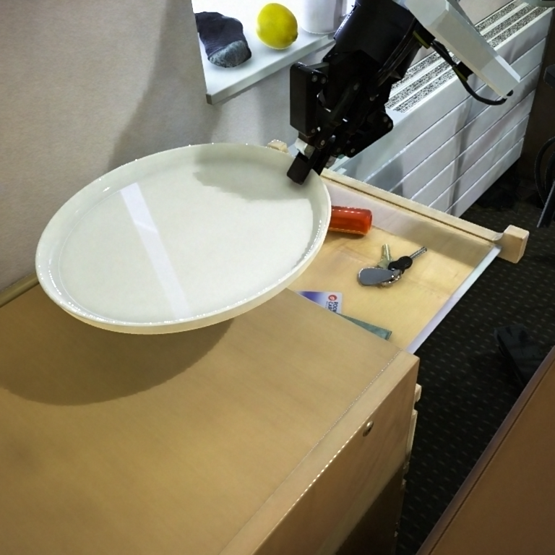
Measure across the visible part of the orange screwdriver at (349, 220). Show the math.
True span ≈ 3.0 cm
Edge pixels: (348, 232), (352, 207)
Span in pixels = √((352 − 348)² + (232 − 207)²) = 25 px
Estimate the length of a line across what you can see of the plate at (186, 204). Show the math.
True span ≈ 26.2 cm
Edge pixels: (36, 275), (330, 202)
Span in pixels = √((330 − 36)² + (275 − 202)²) = 303 px
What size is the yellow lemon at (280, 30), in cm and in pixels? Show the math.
True span ≈ 7.2 cm
Edge pixels: (260, 10), (292, 42)
Span in pixels = √((292 − 260)² + (42 − 10)²) = 45 px
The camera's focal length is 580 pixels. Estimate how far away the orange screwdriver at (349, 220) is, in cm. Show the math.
Depth = focal length × true span ÷ span in pixels = 580 × 3.0 ÷ 25 = 69.6 cm
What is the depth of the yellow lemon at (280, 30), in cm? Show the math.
Depth = focal length × true span ÷ span in pixels = 580 × 7.2 ÷ 45 = 92.8 cm
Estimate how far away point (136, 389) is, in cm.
50.4
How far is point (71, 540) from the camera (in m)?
0.408
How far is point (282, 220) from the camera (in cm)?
51.7
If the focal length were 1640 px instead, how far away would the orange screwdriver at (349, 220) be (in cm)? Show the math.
Depth = focal length × true span ÷ span in pixels = 1640 × 3.0 ÷ 25 = 196.8 cm
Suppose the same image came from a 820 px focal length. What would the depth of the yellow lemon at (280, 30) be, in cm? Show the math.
Depth = focal length × true span ÷ span in pixels = 820 × 7.2 ÷ 45 = 131.2 cm
